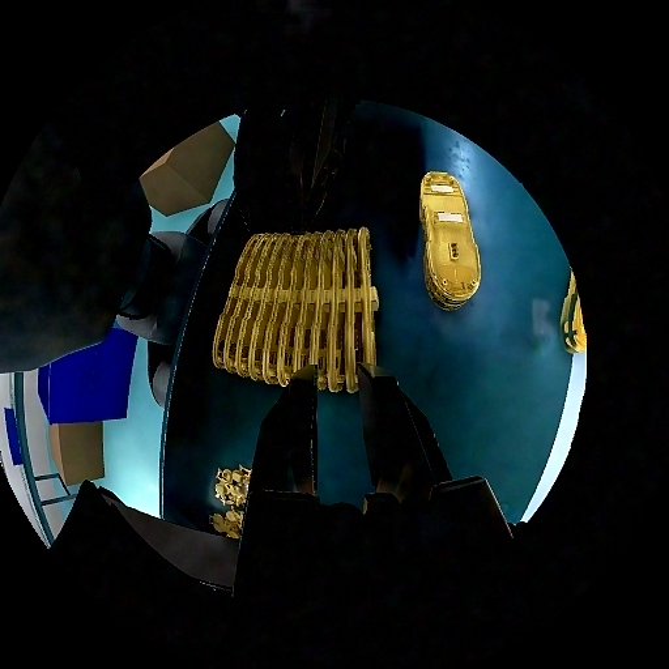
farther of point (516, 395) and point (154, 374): point (154, 374)
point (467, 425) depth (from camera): 133 mm
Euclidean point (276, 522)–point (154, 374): 321 mm
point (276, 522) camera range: 23 mm
